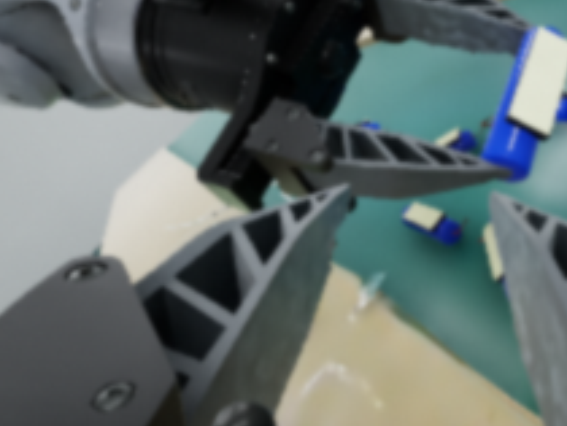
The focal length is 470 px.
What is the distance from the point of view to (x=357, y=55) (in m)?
0.215

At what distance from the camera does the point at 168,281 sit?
7.8 centimetres

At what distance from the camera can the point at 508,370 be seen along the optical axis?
9.09 inches

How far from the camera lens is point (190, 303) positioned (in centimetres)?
7.3

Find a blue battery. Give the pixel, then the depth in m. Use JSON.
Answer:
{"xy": [503, 146], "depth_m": 0.140}

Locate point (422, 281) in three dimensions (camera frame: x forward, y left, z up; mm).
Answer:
(331, -102, -48)

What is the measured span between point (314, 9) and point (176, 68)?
0.211ft

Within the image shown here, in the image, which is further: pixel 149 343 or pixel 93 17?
pixel 93 17

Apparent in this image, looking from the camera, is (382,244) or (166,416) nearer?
(166,416)

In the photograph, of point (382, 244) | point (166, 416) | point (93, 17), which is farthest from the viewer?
point (382, 244)

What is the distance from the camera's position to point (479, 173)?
14.7 cm

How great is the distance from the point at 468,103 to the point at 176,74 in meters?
0.334

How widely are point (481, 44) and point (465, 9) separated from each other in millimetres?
19

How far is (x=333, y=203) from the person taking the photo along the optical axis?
0.105m

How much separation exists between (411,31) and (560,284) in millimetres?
168

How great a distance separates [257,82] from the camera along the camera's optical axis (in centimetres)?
18.3

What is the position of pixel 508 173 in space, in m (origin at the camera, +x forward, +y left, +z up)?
(0.144, -0.076, 0.013)

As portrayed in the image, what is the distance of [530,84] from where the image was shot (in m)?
0.141
